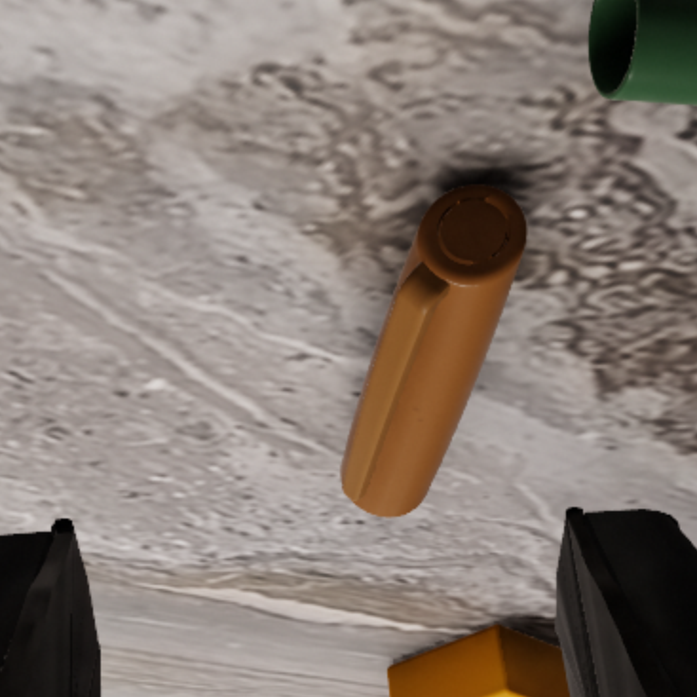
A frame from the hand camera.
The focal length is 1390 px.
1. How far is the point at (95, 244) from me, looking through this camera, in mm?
about 160 mm
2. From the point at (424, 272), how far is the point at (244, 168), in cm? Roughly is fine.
about 2 cm
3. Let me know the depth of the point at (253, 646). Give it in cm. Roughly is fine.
about 27 cm
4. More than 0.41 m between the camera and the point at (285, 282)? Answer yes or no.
no
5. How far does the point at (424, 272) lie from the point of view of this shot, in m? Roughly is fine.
about 0.15 m
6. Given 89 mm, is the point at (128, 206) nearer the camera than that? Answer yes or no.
no
